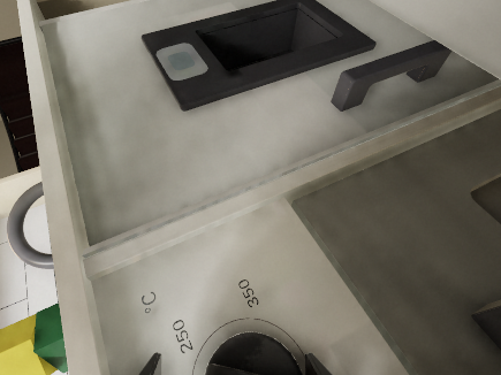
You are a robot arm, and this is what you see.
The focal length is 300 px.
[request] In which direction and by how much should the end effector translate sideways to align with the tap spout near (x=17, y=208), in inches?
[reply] Left: 11.0 in
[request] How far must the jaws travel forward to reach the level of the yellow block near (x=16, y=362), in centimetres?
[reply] 5.8 cm
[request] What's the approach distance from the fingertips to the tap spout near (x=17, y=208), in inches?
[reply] 11.3 in
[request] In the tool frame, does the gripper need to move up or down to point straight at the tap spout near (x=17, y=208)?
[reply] Up
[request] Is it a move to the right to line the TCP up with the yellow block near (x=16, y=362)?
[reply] No
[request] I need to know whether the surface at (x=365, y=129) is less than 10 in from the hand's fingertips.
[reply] Yes
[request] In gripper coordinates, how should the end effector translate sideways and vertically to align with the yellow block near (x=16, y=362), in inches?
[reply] Left: 4.8 in, down: 1.2 in
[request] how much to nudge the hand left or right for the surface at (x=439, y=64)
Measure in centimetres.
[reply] Right: 16.1 cm
